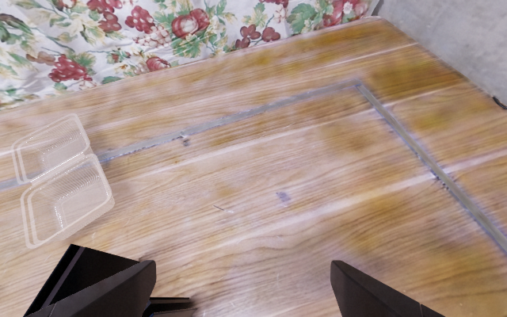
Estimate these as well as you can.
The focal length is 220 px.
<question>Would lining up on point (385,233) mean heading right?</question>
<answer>Yes</answer>
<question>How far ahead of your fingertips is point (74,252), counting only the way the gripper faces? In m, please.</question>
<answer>0.140 metres</answer>
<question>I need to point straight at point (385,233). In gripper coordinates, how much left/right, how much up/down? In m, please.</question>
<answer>Right by 0.206 metres / down by 0.087 metres</answer>
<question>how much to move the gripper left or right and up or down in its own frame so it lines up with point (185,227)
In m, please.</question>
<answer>Left by 0.110 metres / down by 0.091 metres</answer>
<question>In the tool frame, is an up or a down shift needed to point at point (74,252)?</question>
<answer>Down</answer>
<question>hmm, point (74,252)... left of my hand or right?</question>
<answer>Left</answer>
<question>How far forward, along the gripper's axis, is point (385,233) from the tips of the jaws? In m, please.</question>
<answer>0.230 metres</answer>
